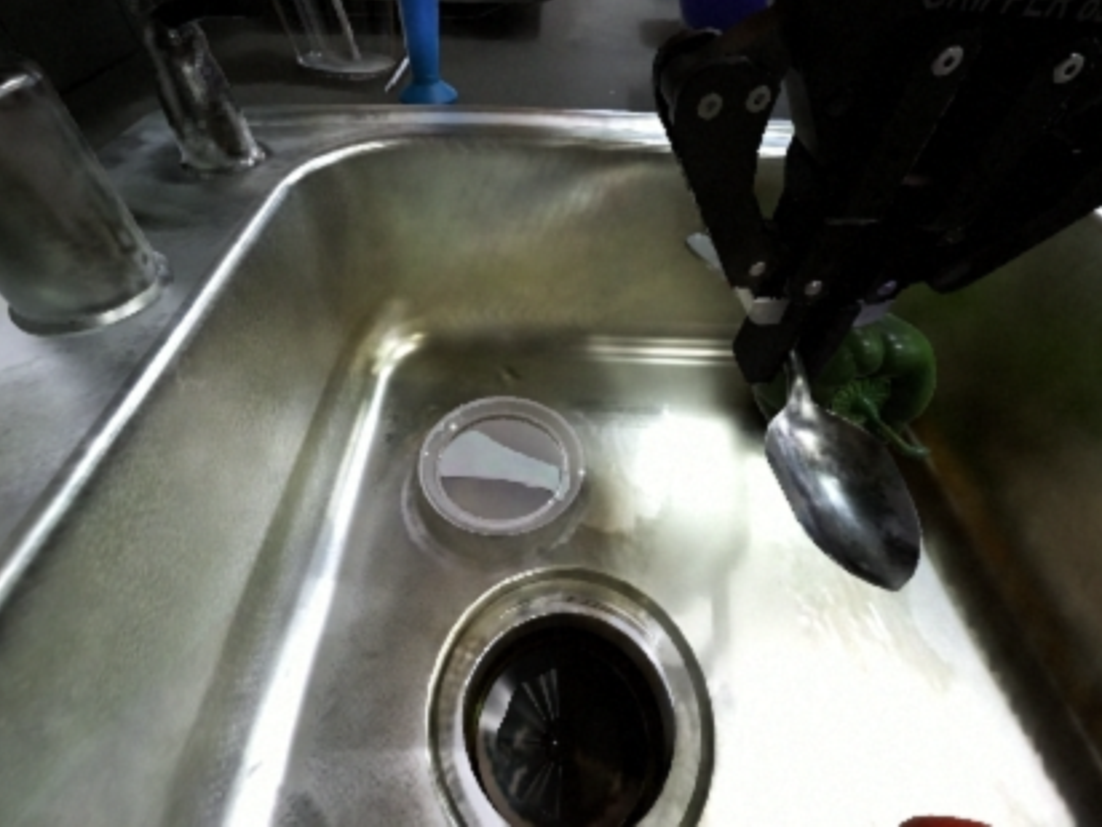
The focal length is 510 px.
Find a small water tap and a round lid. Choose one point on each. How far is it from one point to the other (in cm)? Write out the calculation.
Small water tap: at (212, 116), depth ≈ 21.6 cm
Round lid: at (466, 507), depth ≈ 26.3 cm
Gap across the image ≈ 20.3 cm
Depth gap = 26.3 - 21.6 = 4.7 cm
Distance = sqrt(gap across the image^2 + depth gap^2) = sqrt(20.3^2 + 4.7^2) = 20.8 cm
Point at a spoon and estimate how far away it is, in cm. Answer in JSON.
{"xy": [817, 475], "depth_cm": 15.9}
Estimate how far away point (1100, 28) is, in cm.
10.2
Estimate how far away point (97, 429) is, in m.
0.137
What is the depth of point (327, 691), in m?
0.209
